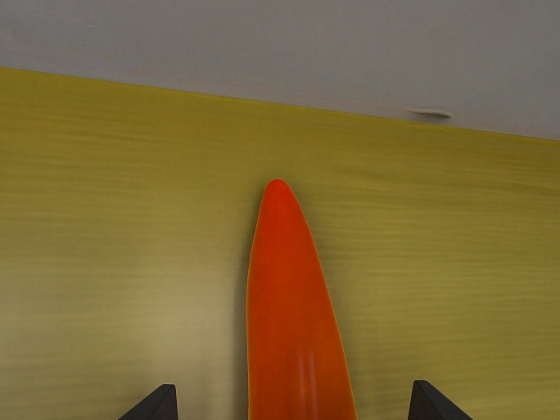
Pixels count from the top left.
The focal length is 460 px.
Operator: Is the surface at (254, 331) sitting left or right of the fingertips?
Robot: left
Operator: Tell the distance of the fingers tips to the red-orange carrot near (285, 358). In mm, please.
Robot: 23 mm
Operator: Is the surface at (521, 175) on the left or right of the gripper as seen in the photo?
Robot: right
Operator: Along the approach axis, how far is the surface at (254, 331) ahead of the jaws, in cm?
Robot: 3.3 cm
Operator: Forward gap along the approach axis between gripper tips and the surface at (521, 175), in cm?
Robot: 14.4 cm
